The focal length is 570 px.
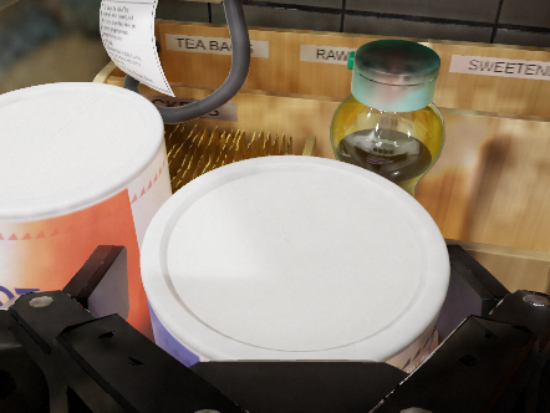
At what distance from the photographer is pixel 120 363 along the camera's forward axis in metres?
0.082

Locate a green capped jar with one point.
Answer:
(378, 116)

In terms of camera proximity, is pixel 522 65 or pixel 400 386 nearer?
pixel 400 386

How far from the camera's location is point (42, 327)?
10.1 cm

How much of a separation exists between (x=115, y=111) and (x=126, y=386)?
139 millimetres

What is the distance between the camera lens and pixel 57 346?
0.089m

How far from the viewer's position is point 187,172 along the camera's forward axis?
0.953 feet

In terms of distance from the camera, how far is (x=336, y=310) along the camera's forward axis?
13.0cm

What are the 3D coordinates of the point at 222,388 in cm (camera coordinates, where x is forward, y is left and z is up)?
(8.9, 0.8, -2.8)

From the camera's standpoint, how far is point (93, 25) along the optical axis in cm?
35.9

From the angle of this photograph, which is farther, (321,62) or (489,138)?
(321,62)

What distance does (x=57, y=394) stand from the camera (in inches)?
3.66

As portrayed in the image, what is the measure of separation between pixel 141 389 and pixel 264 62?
33.2 cm

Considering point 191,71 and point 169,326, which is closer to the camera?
point 169,326

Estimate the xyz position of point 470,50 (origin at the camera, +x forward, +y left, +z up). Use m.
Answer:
(0.352, -0.122, 0.097)

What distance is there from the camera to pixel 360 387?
9.0 centimetres

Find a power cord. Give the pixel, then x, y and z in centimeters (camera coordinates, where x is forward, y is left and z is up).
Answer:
[128, 18], at (26.3, 6.9, 9.0)

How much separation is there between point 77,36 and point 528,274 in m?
0.282

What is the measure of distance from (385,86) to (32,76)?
0.198m
